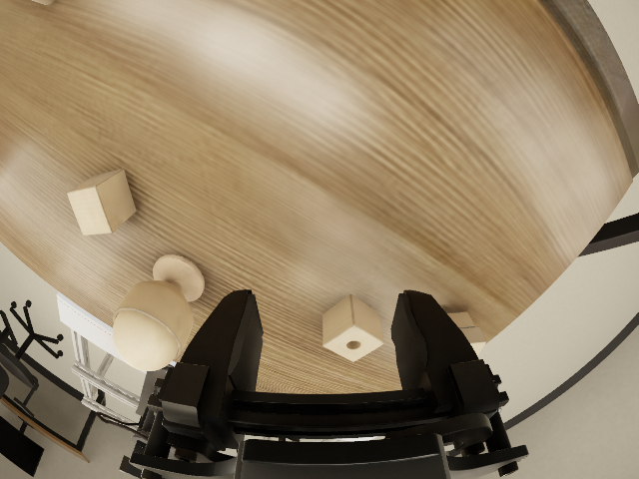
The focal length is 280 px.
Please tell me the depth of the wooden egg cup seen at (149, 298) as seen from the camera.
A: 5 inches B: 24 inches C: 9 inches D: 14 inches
A: 5 inches
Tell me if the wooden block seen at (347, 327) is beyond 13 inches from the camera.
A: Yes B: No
B: No
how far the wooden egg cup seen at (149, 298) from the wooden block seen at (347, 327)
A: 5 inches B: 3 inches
A: 5 inches
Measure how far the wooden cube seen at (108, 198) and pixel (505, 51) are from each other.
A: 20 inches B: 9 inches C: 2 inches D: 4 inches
B: 9 inches
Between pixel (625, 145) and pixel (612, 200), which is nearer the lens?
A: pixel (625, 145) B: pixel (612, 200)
A: pixel (625, 145)
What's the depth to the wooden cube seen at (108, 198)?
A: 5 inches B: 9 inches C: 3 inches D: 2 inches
A: 5 inches
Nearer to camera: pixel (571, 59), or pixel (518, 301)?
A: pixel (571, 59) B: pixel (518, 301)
A: pixel (571, 59)
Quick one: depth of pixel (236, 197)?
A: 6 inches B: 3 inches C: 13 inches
A: 6 inches
